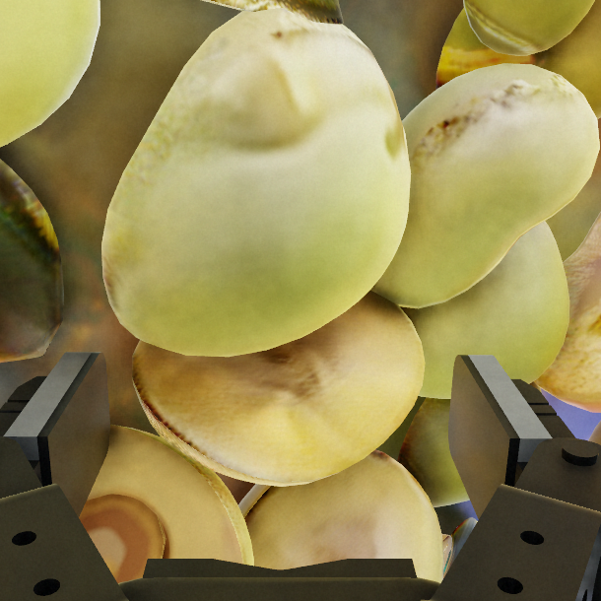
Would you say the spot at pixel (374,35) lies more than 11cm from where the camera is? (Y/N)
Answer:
Y
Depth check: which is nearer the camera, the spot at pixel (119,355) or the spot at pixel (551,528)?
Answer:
spot at pixel (551,528)
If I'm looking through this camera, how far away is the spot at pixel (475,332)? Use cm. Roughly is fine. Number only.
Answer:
17
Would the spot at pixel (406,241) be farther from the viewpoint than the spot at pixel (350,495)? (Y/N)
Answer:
N
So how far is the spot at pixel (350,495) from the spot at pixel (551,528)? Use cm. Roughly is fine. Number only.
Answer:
10
